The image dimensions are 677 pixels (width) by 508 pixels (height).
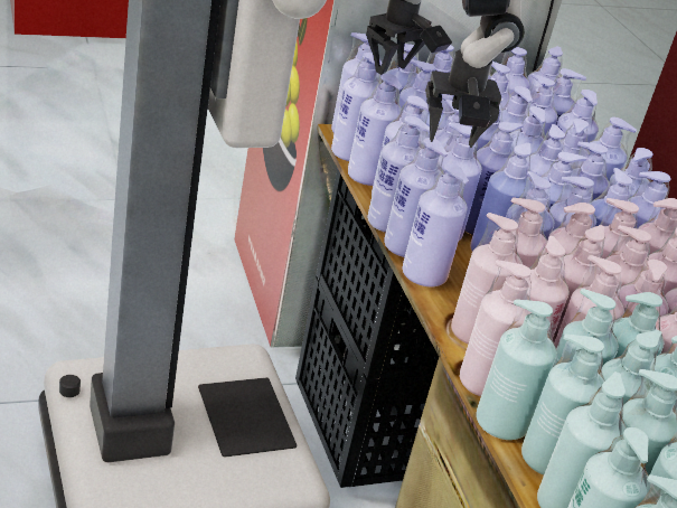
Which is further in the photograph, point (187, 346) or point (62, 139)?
point (62, 139)

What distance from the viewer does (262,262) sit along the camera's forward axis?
2707 millimetres

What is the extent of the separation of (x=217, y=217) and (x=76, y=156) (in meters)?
0.488

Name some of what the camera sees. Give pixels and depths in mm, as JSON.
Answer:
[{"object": "green pump bottle", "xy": [515, 367], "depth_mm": 1517}]

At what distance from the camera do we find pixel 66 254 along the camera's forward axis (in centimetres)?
280.8

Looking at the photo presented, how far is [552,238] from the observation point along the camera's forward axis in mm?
1658

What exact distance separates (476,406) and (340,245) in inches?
27.46

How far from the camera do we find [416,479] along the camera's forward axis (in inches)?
84.60

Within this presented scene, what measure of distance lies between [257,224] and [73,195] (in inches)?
24.26

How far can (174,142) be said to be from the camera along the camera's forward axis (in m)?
1.670

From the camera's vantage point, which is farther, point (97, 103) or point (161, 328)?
point (97, 103)

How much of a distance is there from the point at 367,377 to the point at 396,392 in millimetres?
91

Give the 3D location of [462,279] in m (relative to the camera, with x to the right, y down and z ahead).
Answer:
(0.217, 0.044, 1.914)

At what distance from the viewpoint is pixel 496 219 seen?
1.674 meters

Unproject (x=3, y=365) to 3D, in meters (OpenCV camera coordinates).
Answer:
(-0.746, 0.248, 2.435)

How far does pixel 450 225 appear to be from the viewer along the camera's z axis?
1802 millimetres

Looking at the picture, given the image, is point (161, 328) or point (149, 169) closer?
point (149, 169)

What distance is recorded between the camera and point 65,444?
6.640ft
